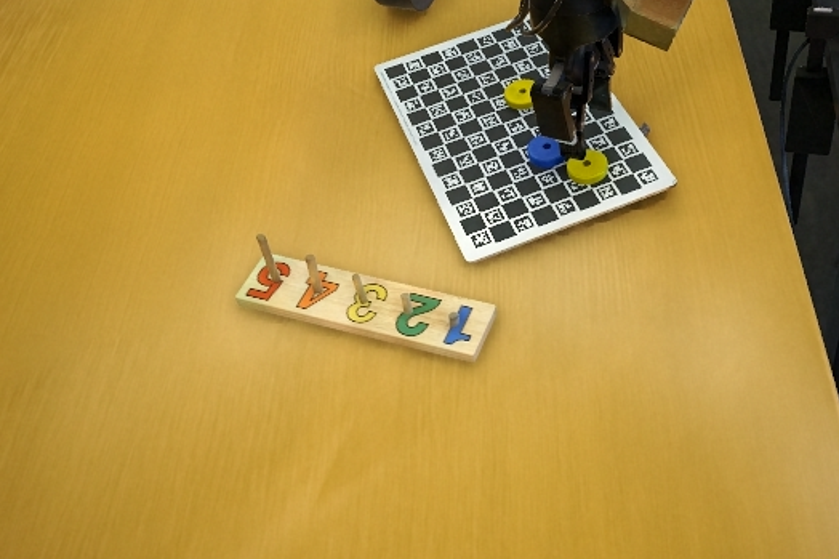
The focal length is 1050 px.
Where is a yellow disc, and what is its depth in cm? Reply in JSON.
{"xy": [583, 175], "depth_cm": 94.2}
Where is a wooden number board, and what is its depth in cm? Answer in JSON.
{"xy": [455, 325], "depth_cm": 84.5}
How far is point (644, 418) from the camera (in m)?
0.785
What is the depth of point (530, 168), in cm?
97.0
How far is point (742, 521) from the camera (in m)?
0.721
